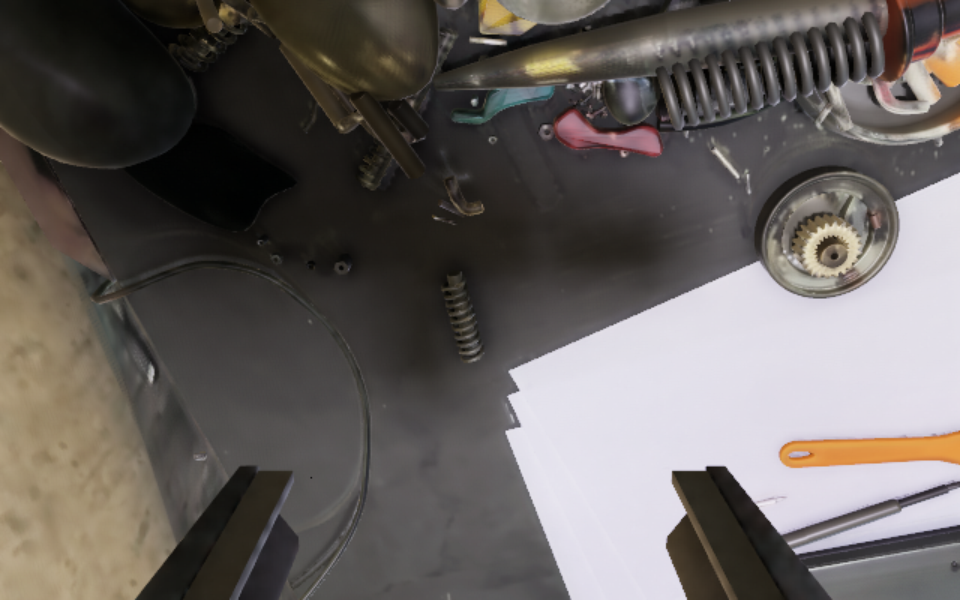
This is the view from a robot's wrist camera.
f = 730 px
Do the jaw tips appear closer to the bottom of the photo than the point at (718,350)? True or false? True
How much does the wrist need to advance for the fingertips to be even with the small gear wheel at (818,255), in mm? 194 millimetres
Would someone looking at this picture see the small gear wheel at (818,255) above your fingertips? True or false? True
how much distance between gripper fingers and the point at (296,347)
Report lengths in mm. 267 millimetres
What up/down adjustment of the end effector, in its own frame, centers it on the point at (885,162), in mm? 54 millimetres up
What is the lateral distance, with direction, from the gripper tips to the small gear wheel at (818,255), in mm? 166 millimetres to the right
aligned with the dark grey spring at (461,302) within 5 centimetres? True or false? True
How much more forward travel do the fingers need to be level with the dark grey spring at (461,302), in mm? 211 millimetres
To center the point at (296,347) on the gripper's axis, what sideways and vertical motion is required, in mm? 107 millimetres to the left and 53 millimetres down
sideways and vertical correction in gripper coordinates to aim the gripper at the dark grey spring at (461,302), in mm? 11 millimetres to the left and 18 millimetres down
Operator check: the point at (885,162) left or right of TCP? Right
